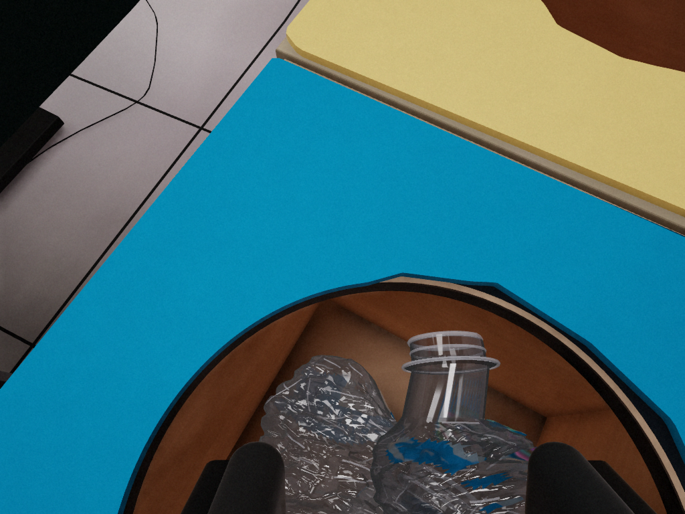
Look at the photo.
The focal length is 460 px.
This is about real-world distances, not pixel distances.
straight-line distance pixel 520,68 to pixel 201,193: 6.7 centimetres
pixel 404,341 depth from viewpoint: 21.6 centimetres
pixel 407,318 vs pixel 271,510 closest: pixel 271,510
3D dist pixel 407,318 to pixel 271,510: 12.5 centimetres
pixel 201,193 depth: 8.3 centimetres
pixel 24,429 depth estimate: 6.8 centimetres
